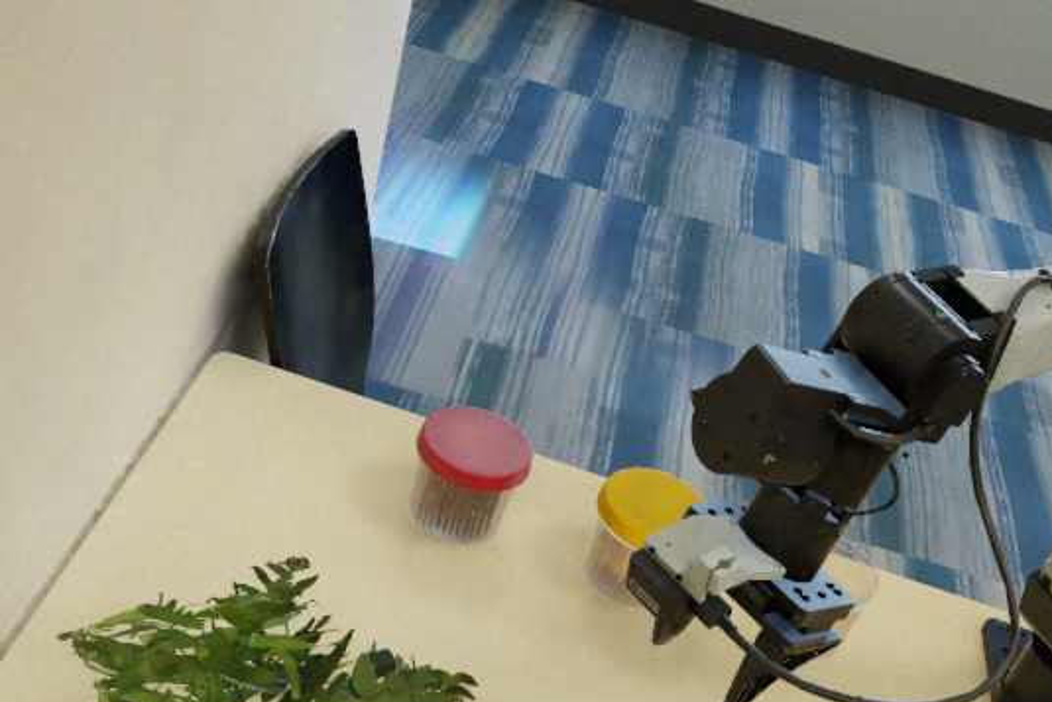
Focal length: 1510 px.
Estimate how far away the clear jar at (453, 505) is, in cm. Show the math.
Real size ≈ 7.8 cm
Opposite edges: (409, 489), (501, 523)
Size in the image = √((501 − 409)² + (523 − 489)²) = 98 px
Depth = focal length × real size / size in the image = 1510 × 7.8 / 98 = 120.2 cm
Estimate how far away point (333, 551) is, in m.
1.152
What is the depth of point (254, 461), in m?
1.209
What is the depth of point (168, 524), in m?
1.119
